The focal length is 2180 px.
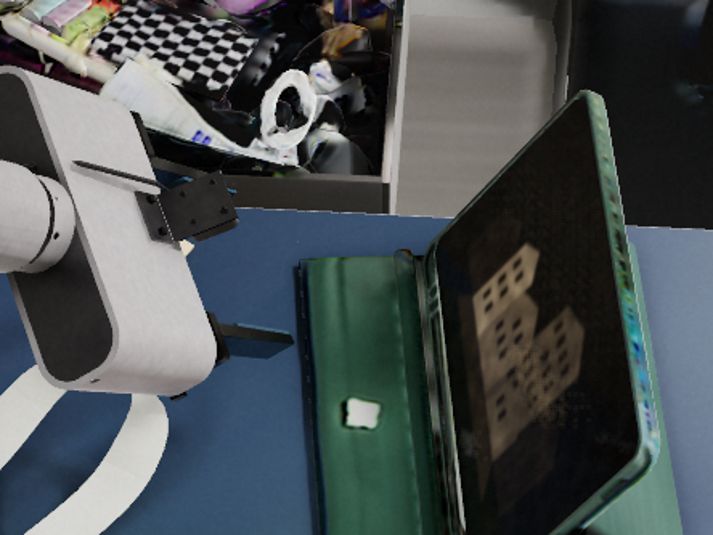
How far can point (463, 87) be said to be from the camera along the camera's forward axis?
2.253 m

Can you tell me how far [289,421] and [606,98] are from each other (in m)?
1.070

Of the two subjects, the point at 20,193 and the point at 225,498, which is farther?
the point at 225,498

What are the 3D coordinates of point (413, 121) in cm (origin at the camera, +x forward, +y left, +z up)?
(229.7, -6.0, 15.4)

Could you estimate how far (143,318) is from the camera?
1023mm

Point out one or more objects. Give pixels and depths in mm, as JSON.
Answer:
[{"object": "tablet", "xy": [525, 434], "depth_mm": 1129}]

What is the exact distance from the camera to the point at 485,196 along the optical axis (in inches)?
49.01

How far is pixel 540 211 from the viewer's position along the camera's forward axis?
3.889ft

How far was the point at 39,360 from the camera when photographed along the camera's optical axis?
102.0cm

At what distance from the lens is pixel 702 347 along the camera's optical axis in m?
1.256

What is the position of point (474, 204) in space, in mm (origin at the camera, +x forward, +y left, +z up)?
(1254, -68, 36)

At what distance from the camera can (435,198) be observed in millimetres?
2387

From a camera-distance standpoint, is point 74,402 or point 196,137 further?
point 196,137

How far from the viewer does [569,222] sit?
3.789 feet

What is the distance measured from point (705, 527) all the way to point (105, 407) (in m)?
0.342

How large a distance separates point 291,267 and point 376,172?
42.6cm

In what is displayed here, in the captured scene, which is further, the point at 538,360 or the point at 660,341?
the point at 660,341

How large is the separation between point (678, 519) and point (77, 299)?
1.187 ft
